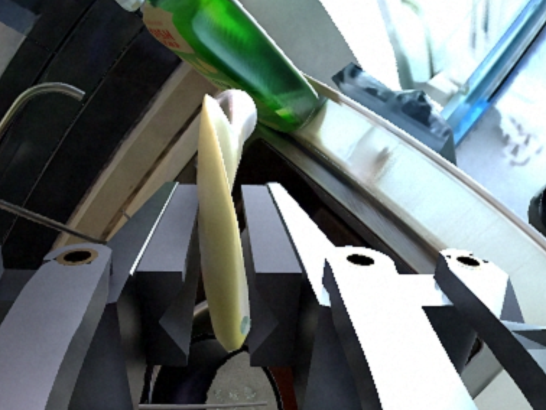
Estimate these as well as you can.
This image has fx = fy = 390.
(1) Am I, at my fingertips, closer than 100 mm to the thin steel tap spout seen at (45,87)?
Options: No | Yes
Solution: No
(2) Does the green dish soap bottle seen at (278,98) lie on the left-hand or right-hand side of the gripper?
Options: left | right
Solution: right
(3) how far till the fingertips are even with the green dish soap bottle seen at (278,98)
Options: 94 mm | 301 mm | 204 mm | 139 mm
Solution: 301 mm
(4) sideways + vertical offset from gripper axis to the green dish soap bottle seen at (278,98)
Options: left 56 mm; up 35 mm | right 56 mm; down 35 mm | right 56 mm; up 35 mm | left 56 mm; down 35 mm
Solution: right 56 mm; up 35 mm
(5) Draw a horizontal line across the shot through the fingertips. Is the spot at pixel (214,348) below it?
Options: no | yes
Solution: yes
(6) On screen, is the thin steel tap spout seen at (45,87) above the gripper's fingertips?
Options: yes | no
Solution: yes
